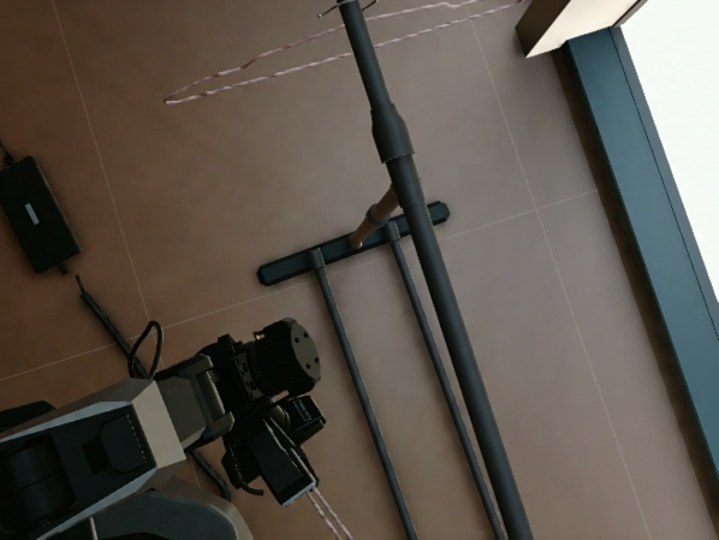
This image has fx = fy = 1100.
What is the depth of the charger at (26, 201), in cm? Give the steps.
Physical size ≈ 25.6 cm
Opposite edges: (4, 157), (64, 274)
Size in the image = √((64 − 4)² + (274 − 157)²) = 131 px
Depth = focal length × physical size ÷ size in the image = 1100 × 25.6 ÷ 131 = 215.0 cm
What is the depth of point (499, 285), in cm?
205.1
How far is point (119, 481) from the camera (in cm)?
83.9
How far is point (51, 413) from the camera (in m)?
0.868
